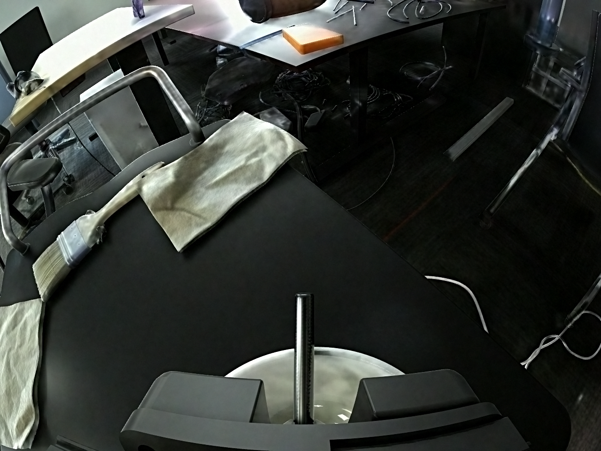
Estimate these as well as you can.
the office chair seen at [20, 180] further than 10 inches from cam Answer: yes
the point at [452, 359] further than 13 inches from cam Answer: no
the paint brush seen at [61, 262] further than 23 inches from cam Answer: no
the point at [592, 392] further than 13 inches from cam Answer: yes
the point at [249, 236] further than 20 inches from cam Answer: no
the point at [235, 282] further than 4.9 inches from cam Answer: yes
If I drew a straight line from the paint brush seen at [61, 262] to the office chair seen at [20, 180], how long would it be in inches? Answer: 21.2
